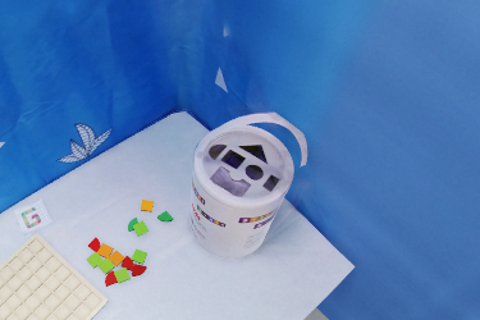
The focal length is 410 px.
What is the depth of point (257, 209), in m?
0.676
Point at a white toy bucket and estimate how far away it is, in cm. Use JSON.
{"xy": [238, 225], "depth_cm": 71.6}
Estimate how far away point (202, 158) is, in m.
0.712
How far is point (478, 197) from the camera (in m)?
0.539
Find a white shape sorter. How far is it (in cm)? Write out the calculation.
Location: (242, 132)
Edge pixels: (208, 132), (290, 186)
Size in pixels = sqrt((290 - 208)^2 + (186 - 132)^2) = 98 px
True size ≈ 17.9 cm
Depth = focal length * true size / size in pixels = 410 * 17.9 / 98 = 74.9 cm
